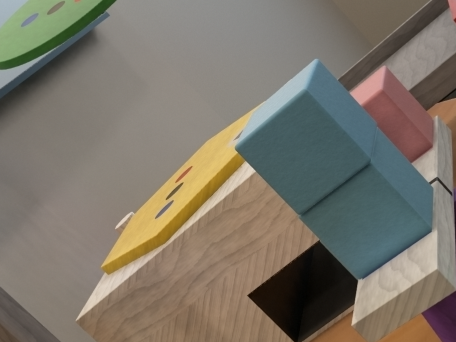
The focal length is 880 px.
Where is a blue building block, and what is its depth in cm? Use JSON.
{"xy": [299, 121], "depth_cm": 25.9}
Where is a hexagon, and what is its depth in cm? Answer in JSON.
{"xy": [189, 190], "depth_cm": 45.3}
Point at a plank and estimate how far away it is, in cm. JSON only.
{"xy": [431, 255], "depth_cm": 25.5}
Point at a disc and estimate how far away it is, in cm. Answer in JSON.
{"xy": [27, 23], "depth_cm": 56.4}
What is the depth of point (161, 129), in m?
1.51
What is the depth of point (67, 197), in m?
1.17
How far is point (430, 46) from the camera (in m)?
0.46
